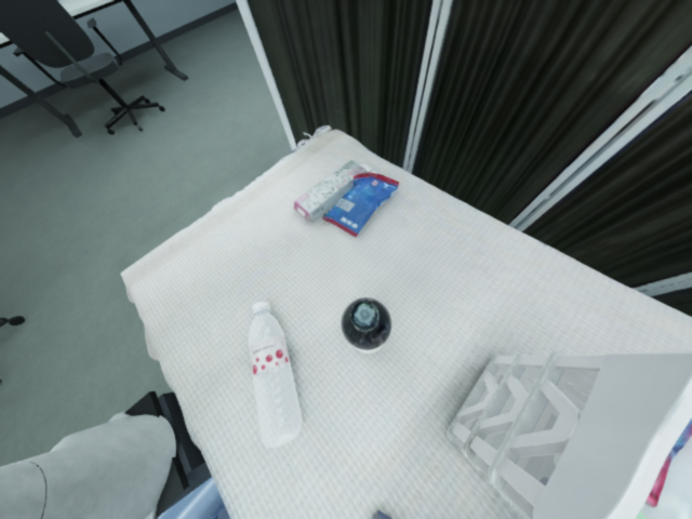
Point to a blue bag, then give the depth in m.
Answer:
[351, 218], 0.481 m

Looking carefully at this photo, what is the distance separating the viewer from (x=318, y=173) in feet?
1.926

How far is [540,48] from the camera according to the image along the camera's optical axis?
0.481m

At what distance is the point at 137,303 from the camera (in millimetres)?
468

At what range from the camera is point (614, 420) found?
0.143 meters

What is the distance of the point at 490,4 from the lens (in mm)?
466

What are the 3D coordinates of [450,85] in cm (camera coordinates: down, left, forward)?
(-52.8, -31.7, 61.8)

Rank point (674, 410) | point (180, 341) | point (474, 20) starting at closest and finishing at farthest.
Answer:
point (674, 410) → point (180, 341) → point (474, 20)

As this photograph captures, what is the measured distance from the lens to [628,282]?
2.737 ft

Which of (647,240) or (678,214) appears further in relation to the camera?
(647,240)

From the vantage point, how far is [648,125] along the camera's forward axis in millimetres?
484

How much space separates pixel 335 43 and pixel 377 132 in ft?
0.956

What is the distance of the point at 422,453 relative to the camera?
11.90 inches

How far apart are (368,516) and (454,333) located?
0.289 meters

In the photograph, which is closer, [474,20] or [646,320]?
[646,320]

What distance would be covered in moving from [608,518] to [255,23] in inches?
40.23

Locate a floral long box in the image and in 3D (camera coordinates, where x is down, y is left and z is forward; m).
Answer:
[314, 200], at (-0.143, 0.077, 0.494)

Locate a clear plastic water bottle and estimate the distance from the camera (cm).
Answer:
[271, 403], 29.9 cm

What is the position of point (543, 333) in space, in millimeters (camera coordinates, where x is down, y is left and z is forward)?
(128, -341, 352)

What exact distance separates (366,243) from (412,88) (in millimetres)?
577
